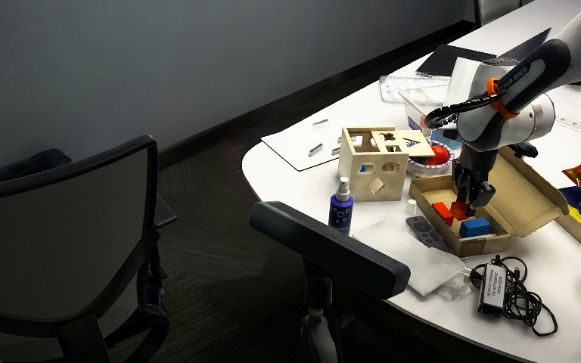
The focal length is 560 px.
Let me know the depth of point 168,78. about 2.73 m
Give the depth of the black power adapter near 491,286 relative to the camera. about 1.12 m
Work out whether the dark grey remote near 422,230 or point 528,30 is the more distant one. point 528,30
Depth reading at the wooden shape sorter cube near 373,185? about 1.46 m
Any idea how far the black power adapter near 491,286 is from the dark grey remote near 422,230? about 0.23 m
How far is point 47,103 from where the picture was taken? about 2.32 m
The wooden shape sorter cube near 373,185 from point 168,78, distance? about 1.59 m
